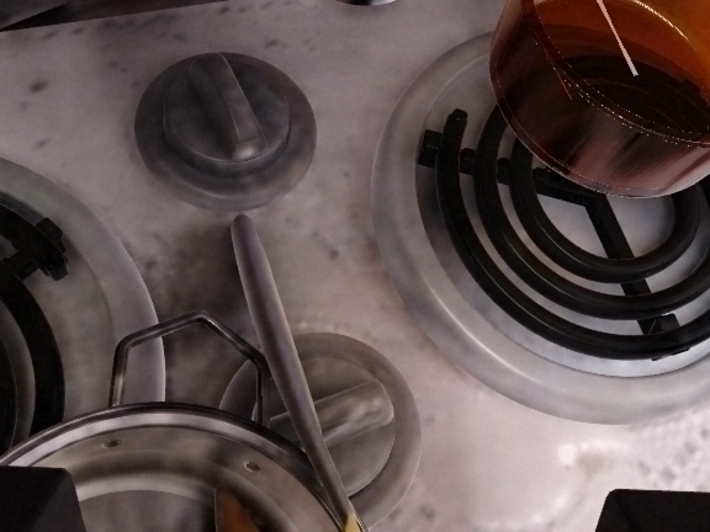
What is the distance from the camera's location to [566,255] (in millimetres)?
213

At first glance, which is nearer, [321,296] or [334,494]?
[334,494]

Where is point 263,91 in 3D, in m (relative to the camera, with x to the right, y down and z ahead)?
(-0.027, -0.052, 0.224)

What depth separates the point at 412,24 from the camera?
259mm

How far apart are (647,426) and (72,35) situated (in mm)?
208

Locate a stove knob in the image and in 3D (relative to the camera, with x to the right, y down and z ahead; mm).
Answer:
(229, 117), at (-34, -41, 208)

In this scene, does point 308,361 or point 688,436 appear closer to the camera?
point 308,361

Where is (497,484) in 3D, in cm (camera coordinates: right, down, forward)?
(3.8, 5.9, 20.3)

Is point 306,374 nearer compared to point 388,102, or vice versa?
point 306,374

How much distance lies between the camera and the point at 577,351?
0.679ft

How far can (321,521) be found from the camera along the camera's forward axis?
6.79 inches

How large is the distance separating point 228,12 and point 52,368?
0.430 ft

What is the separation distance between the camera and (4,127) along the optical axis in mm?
218

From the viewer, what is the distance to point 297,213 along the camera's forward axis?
0.735 ft

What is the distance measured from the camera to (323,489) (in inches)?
6.68

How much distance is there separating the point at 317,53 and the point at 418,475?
0.448 ft

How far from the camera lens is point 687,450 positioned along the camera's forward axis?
0.710ft
